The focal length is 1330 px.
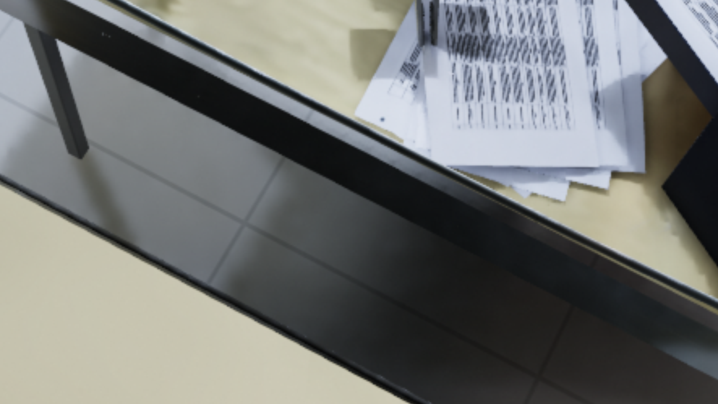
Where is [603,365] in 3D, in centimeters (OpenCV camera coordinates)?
(43.8, 29.3, 239.9)

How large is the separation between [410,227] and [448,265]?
0.10 m

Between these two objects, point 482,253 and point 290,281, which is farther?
point 290,281

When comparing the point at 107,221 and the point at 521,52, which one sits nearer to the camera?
the point at 521,52

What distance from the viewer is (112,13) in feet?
8.50

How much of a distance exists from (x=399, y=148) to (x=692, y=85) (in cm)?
33.9

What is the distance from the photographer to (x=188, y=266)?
7.923 feet

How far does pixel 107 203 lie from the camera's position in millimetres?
2449

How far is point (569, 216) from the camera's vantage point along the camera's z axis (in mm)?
1677

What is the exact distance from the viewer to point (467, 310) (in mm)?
2420

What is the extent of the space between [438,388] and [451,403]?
0.112 feet

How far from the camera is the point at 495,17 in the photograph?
173.8 centimetres

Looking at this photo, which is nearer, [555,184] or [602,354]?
[555,184]

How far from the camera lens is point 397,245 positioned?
2.46m

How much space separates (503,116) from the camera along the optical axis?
1686 millimetres

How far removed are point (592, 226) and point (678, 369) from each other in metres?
0.83

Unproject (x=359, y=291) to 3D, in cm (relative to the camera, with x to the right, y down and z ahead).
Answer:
(0.0, 16.2, 241.9)
